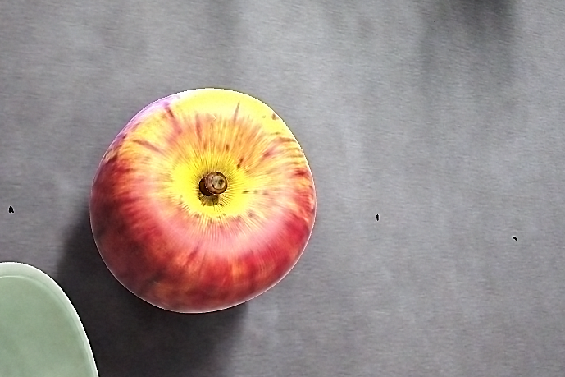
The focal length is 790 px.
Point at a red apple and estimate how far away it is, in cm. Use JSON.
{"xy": [178, 174], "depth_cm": 23.0}
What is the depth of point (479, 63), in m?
0.366
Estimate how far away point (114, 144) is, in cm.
23.9
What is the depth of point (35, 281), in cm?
17.3
